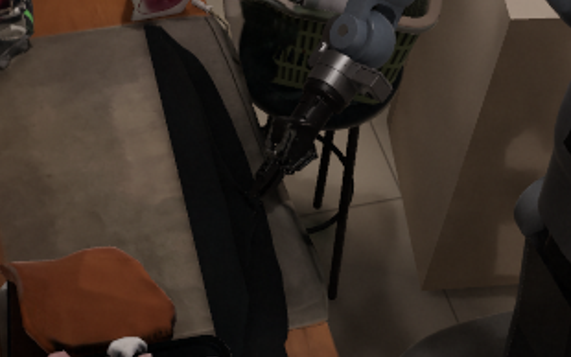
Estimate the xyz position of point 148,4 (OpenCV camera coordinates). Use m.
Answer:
(-0.223, -0.283, 2.370)

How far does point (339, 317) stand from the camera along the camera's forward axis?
10.444 feet

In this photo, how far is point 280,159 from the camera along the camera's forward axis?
7.049ft

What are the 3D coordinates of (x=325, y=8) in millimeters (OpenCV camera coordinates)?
(66, -287, 2483)

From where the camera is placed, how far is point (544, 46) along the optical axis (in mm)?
2658

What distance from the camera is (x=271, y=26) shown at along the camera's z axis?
2.54 m

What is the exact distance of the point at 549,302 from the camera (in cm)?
232.8

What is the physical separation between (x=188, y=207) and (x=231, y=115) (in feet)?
0.67

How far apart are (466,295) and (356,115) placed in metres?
0.74

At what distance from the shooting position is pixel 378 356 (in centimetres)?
313.4

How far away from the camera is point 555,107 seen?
9.202ft

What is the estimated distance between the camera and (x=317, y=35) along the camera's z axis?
253.9 cm

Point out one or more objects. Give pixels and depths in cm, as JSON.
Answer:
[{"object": "black trousers", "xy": [244, 264], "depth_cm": 208.8}]
